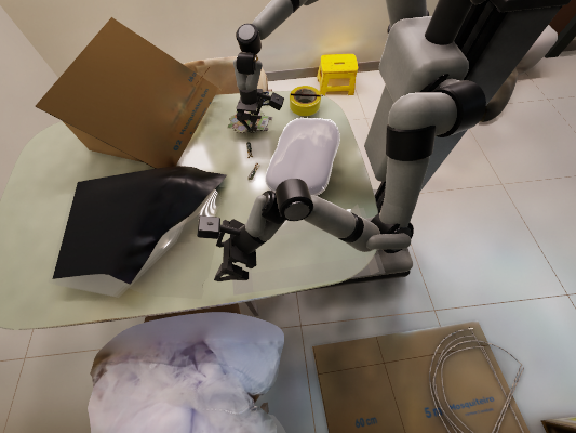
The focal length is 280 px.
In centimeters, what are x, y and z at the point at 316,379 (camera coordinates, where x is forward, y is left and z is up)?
(128.3, -12.7, -74.8)

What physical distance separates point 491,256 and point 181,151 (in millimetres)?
1665

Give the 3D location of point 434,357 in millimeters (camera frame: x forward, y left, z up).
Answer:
(1324, -682, -658)

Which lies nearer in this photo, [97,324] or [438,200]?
[97,324]

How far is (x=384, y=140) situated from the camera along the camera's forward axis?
2.672ft

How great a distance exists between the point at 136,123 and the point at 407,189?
2.735ft

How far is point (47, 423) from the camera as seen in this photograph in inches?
46.83

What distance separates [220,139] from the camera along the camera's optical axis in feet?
3.239

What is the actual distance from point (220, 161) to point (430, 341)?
4.170ft

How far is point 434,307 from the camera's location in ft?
4.712

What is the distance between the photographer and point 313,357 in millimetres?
1325

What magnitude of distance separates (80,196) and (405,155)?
2.945ft

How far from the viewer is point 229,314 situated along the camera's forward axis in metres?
0.939

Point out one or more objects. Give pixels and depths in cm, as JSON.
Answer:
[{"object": "cardboard box", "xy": [114, 103], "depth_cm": 85.9}, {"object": "flat cardboard", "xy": [392, 388], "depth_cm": 126.5}, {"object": "yellow folding stool", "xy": [327, 73], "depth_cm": 202.8}, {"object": "yellow tape roll", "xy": [307, 107], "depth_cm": 100.4}, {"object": "black mailing bag", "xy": [126, 219], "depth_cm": 76.8}]

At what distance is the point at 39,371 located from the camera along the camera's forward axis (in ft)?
4.208

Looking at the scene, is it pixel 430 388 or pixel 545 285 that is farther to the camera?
pixel 545 285

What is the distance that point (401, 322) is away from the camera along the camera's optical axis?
4.604ft

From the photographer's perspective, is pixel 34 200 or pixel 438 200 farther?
pixel 438 200
